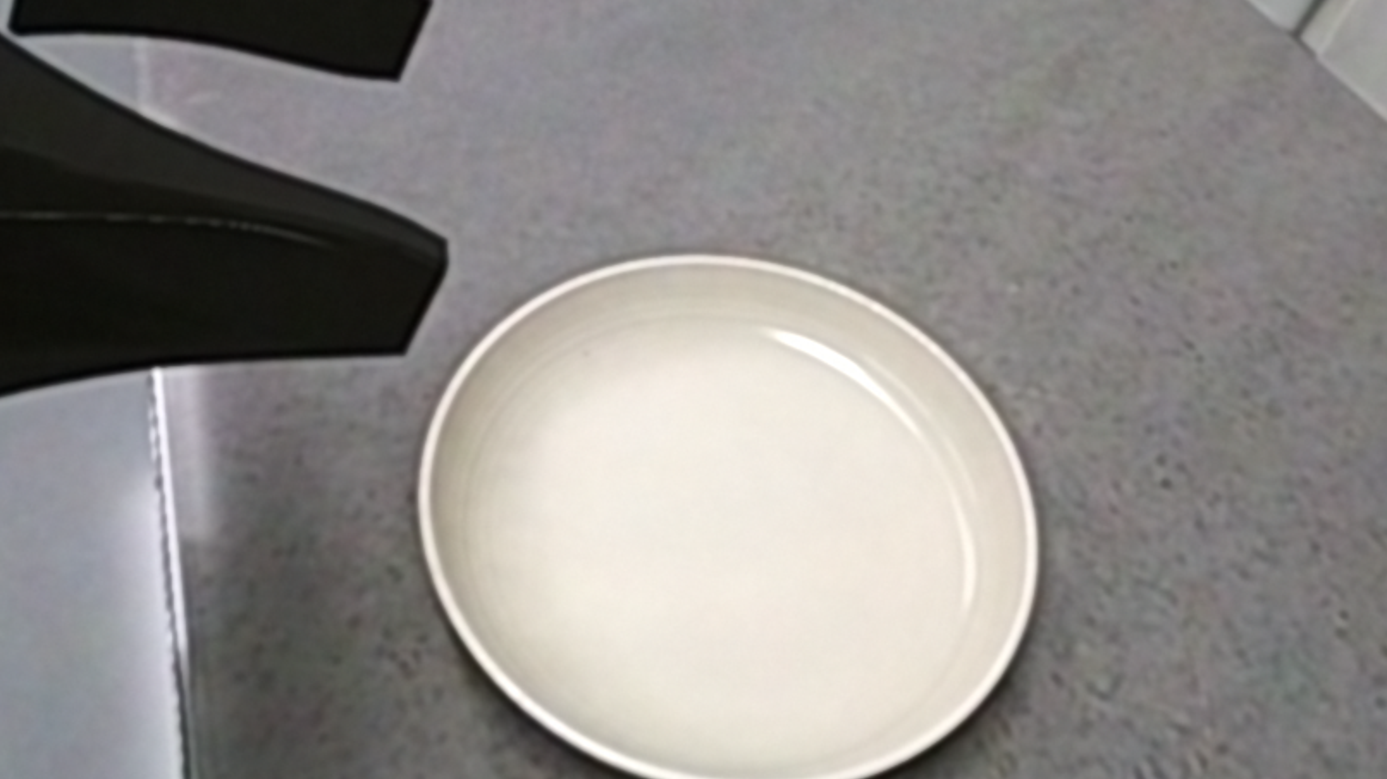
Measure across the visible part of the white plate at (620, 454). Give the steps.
Real span ≈ 19.7 cm
Opposite edges: (422, 525), (1034, 525)
Span in pixels = 1034 − 422 = 612 px
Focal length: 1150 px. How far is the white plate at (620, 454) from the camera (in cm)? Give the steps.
Distance from the camera = focal length × real span ÷ span in pixels = 1150 × 19.7 ÷ 612 = 37.0 cm
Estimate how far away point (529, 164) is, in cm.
50.0
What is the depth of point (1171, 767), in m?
0.36
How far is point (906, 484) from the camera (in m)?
0.41
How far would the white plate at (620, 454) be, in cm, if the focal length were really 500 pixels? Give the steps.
Distance from the camera = focal length × real span ÷ span in pixels = 500 × 19.7 ÷ 612 = 16.1 cm
